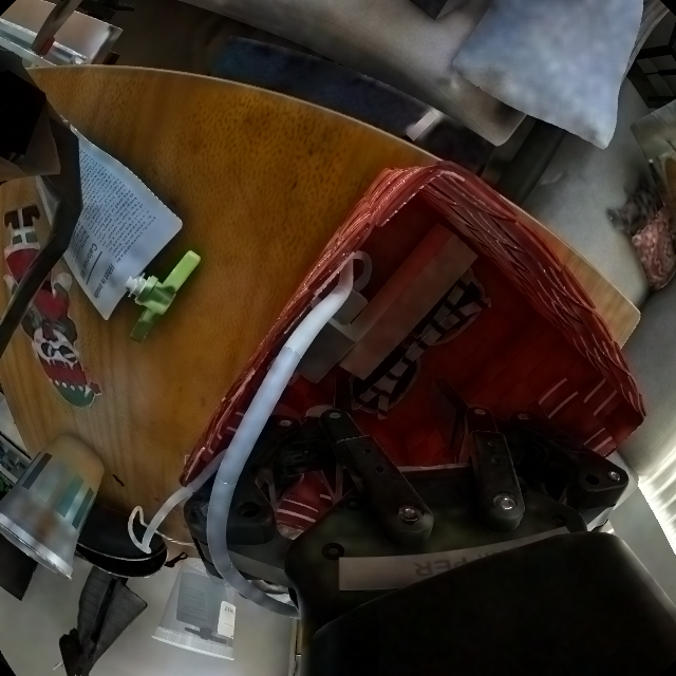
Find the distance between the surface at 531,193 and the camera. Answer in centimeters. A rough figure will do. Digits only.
68
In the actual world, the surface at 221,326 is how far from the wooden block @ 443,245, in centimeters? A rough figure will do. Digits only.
12
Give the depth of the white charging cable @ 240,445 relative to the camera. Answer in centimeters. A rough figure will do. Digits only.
4
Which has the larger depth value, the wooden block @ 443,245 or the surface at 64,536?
surface at 64,536
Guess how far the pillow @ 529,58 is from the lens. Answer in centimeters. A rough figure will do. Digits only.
37
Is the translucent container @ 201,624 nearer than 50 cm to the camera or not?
yes
